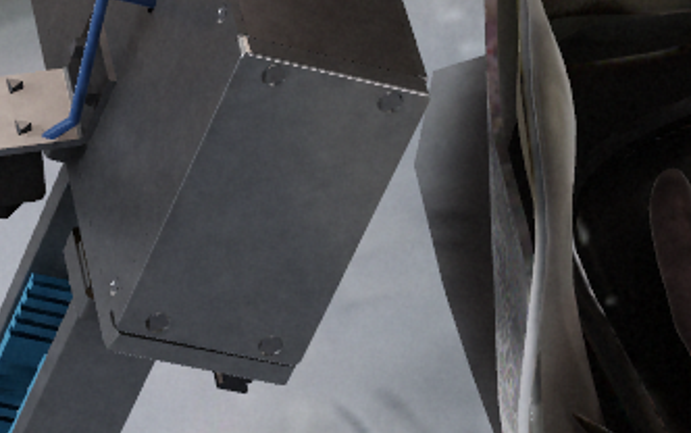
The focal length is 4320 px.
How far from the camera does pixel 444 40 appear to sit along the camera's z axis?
1.161 metres

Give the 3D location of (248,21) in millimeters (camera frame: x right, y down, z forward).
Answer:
(-20, -41, 905)

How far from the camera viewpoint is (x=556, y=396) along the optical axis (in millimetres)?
977

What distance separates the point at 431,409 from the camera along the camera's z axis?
111.0cm

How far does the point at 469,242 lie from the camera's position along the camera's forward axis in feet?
3.524

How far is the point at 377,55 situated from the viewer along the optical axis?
915mm

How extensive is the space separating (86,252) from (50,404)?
0.195 ft

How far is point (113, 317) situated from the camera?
939 mm

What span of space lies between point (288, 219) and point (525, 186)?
0.165 m

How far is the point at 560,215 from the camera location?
96.3 centimetres

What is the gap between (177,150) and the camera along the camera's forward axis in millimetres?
920

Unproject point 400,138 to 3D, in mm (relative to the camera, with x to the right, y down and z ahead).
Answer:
(12, -17, 916)

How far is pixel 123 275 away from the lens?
0.936 m

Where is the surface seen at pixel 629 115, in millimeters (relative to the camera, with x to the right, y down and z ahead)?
(71, -25, 1080)
